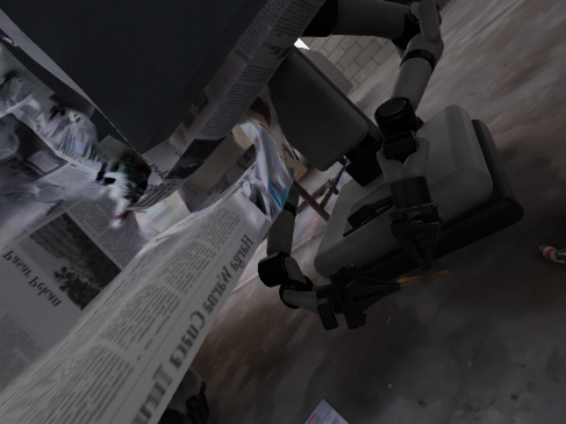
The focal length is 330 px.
**Determine the additional camera distance of the point at x=460, y=389 over the point at x=231, y=107.**
0.239 m.

**depth check: the point at x=429, y=30 vs the point at x=288, y=128, which is farther**
The point at x=288, y=128.

**At what distance from the camera does the point at x=249, y=162 appear?**
0.566 m.

**quick q: the point at x=484, y=393 under 0.8 m from the cam?**
Yes.

**How far away from the viewer does the point at x=227, y=62 sit?**
0.388 m.

